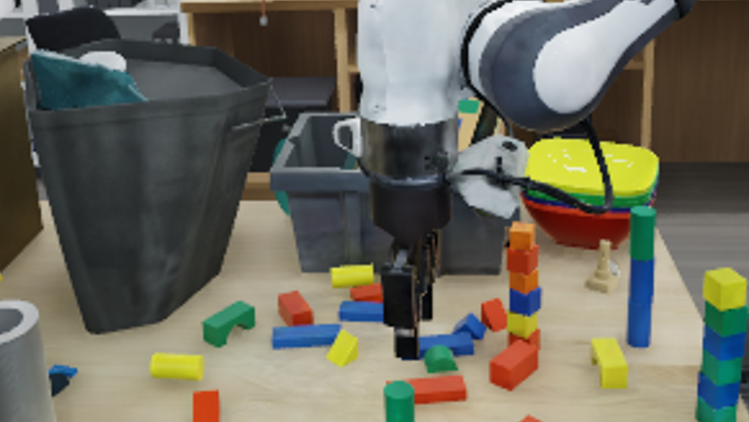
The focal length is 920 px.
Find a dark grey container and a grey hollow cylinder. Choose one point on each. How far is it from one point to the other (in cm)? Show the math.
Dark grey container: pixel (194, 147), depth ≈ 121.6 cm
Grey hollow cylinder: pixel (9, 358), depth ≈ 93.4 cm
Difference across the image ≈ 24.1 cm
Depth difference = 121.6 − 93.4 = 28.2 cm
Distance = √(difference across the image² + depth difference²) = √(24.1² + 28.2²) = 37.1 cm
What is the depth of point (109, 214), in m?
1.197
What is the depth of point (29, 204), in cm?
151.4
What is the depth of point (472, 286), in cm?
130.5
